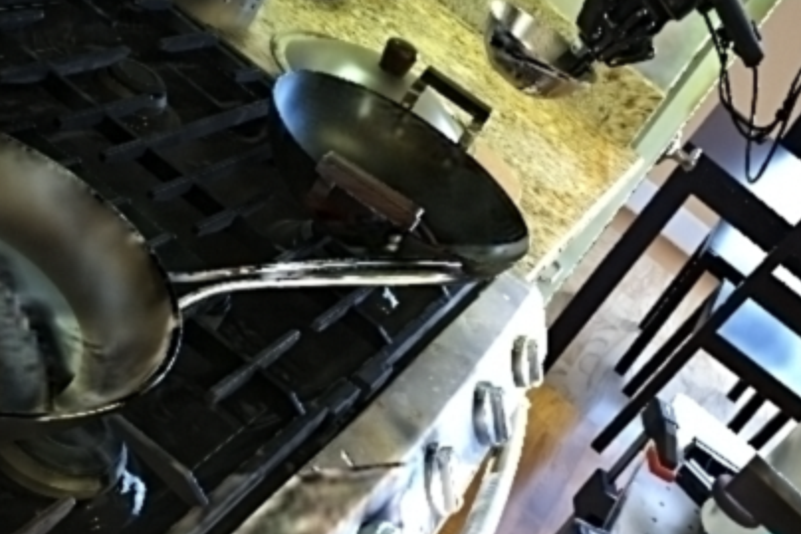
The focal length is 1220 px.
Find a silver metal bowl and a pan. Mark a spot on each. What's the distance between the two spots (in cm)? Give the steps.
Silver metal bowl: at (518, 48), depth ~ 119.2 cm
Pan: at (391, 163), depth ~ 118.3 cm
Offset across the image ~ 16.7 cm
Depth offset = 119.2 - 118.3 = 0.9 cm
Total distance = sqrt(offset across the image**2 + depth offset**2) = sqrt(16.7**2 + 0.9**2) = 16.7 cm
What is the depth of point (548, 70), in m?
1.199
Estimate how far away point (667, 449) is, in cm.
135.5
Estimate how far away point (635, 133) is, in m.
1.934
